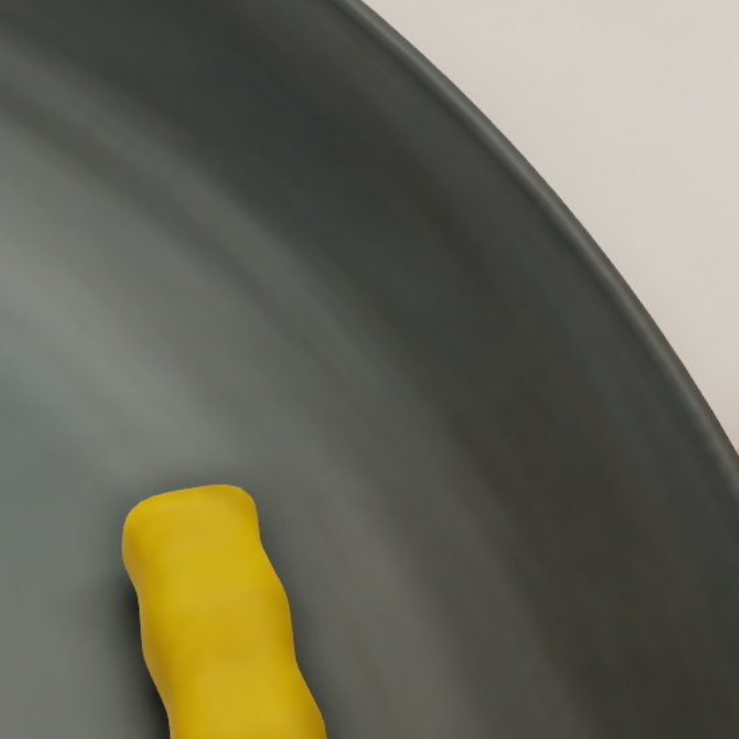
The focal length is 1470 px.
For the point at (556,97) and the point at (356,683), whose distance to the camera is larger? the point at (556,97)
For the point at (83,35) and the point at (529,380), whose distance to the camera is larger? the point at (83,35)
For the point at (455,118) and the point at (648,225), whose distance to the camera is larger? the point at (648,225)
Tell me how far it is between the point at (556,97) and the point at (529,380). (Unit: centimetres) 7.8 cm
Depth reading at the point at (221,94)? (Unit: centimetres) 14.9 cm
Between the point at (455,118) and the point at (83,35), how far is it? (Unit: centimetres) 4.4 cm
